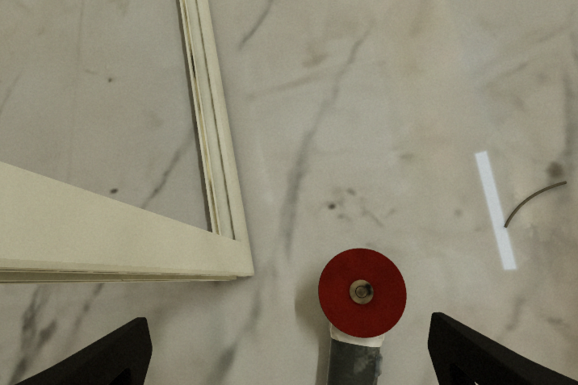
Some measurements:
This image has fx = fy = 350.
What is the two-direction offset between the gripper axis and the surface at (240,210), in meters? 0.069 meters left and 0.128 meters down
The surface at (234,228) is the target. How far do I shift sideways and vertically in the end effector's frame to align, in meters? 0.074 meters left and 0.139 meters down
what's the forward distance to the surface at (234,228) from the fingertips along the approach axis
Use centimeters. 35.4 centimeters
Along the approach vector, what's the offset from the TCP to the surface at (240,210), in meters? 0.392 meters
